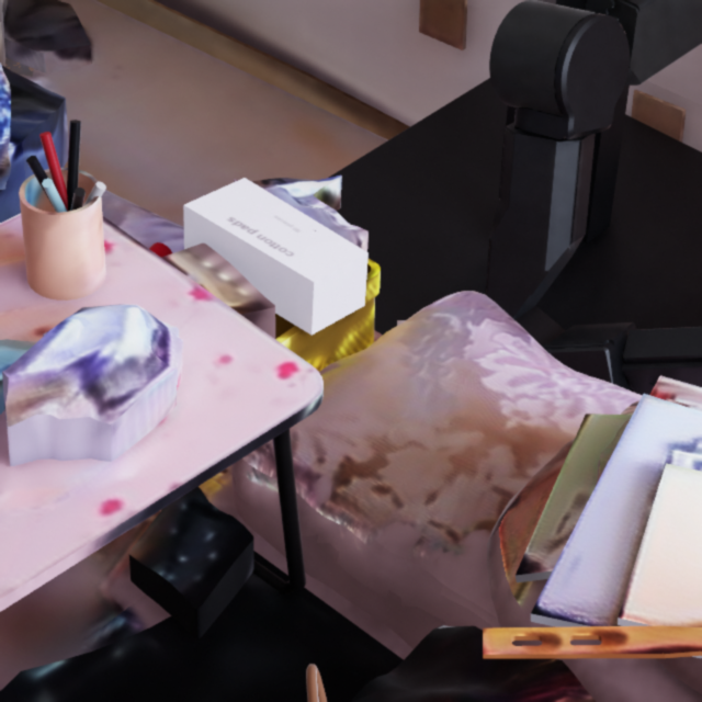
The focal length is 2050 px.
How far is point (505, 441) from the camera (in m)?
1.953
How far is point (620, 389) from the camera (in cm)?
203.5
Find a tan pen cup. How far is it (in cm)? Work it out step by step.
Pixel: (59, 205)
Edges: (21, 214), (101, 207)
Apparent size = √((101 - 21)² + (214 - 207)²) = 80 px
Physical size ≈ 7.1 cm
Distance = focal length × physical size / apparent size = 2050 × 7.1 / 80 = 181.9 cm
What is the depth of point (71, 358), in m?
1.706
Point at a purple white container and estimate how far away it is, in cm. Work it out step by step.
Pixel: (86, 406)
Edges: (3, 387), (180, 379)
Apparent size = √((180 - 3)² + (387 - 379)²) = 177 px
Physical size ≈ 14.8 cm
Distance = focal length × physical size / apparent size = 2050 × 14.8 / 177 = 171.4 cm
